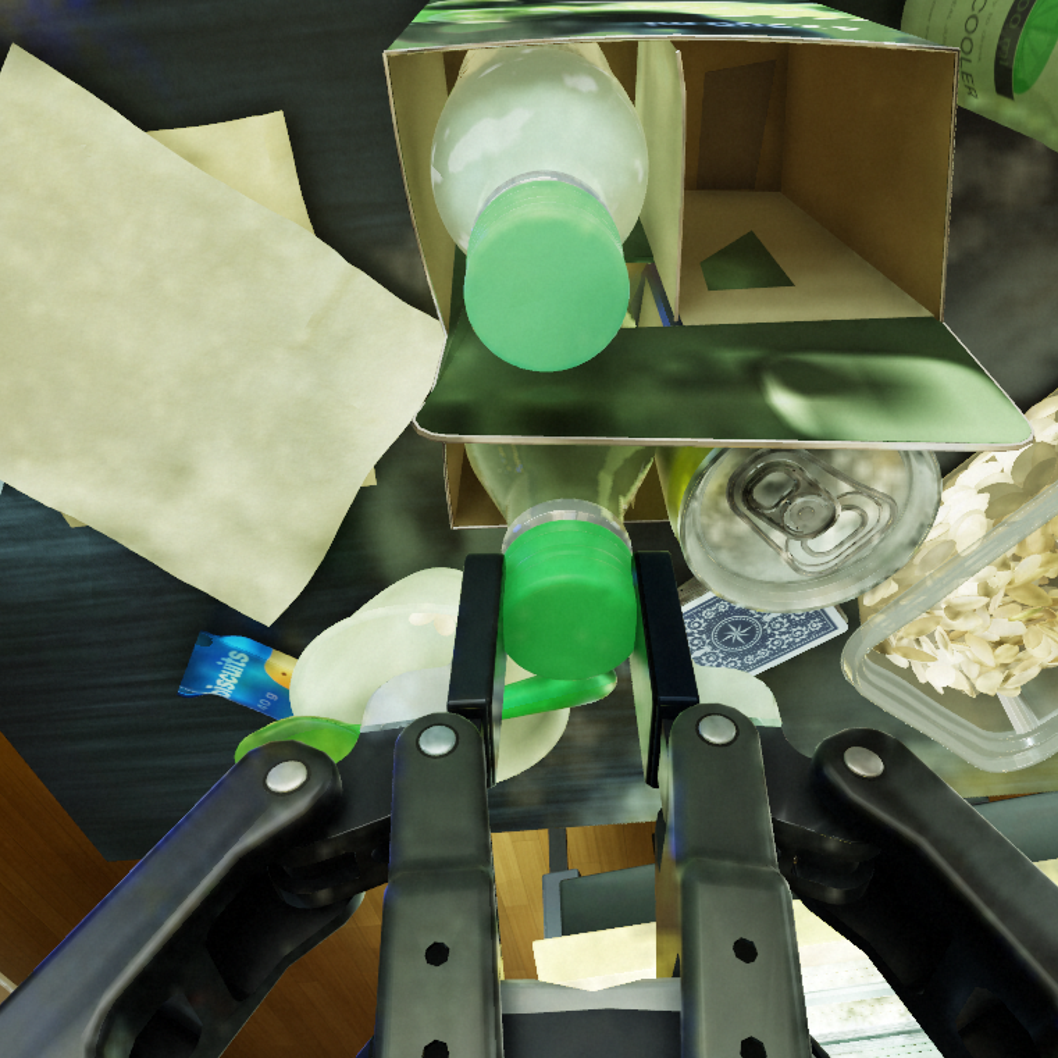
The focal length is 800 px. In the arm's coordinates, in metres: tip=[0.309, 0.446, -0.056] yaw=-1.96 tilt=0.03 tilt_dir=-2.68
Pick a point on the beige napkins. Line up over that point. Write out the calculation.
Beige napkins: pixel (107, 299)
Where the gripper would land: (565, 550)
Error right in the picture ~ -0.154 m
Error up in the picture ~ -0.007 m (measured parallel to the ground, though from here the point appears above the landing spot)
Picture right, in the arm's axes = (cos(yaw), sin(yaw)) = (cos(-1.96), sin(-1.96)) = (-0.379, -0.925)
Picture up, in the arm's axes = (-sin(yaw), cos(yaw)) = (0.925, -0.379)
Move = error right * picture right + error up * picture up = -0.154 * (-0.379, -0.925) + (-0.007) * (0.925, -0.379) = (0.052, 0.145) m
Target = tip + move = (0.309, 0.446) + (0.052, 0.145) = (0.361, 0.591) m
Length of the move = sqrt(0.052**2 + 0.145**2) = 0.154 m
Lined up to begin with (within 0.02 m)? 0.154 >= 0.02, so no
